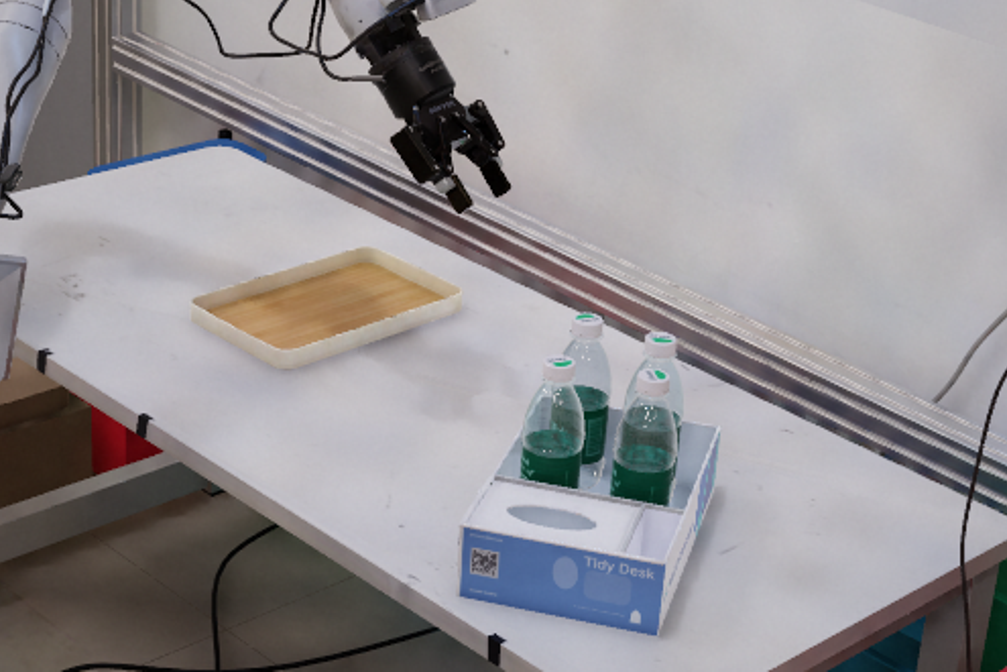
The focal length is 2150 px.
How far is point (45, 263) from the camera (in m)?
2.713
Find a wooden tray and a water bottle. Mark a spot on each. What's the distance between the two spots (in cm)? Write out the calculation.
Wooden tray: pixel (281, 320), depth: about 259.8 cm
Water bottle: pixel (654, 426), depth: about 209.9 cm
Offset in the image plane: about 43.7 cm
Depth offset = 259.8 - 209.9 = 49.9 cm
Distance = sqrt(offset in the image plane^2 + depth offset^2) = sqrt(43.7^2 + 49.9^2) = 66.3 cm
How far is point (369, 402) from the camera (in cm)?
242.9
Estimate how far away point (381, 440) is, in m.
2.347
